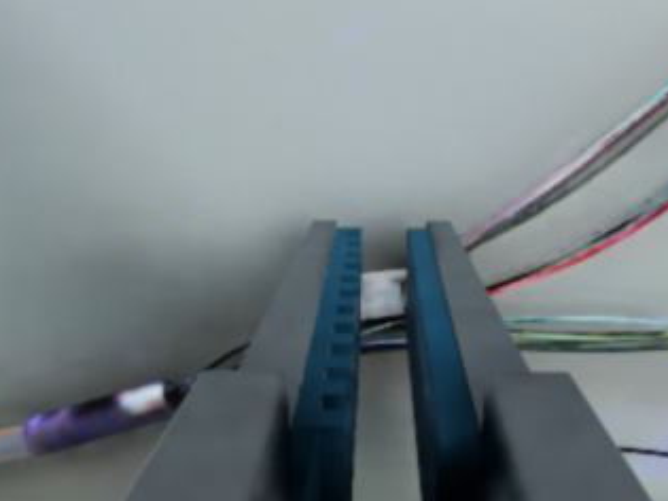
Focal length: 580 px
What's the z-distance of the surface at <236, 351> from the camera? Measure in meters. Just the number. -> 0.105
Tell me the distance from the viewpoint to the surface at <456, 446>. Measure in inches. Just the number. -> 1.6
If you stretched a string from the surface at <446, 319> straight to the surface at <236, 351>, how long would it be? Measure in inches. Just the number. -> 2.2
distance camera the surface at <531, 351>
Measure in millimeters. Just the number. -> 107
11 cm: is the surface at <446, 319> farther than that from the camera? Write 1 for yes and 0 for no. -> 0
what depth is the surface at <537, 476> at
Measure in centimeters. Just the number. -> 2.9
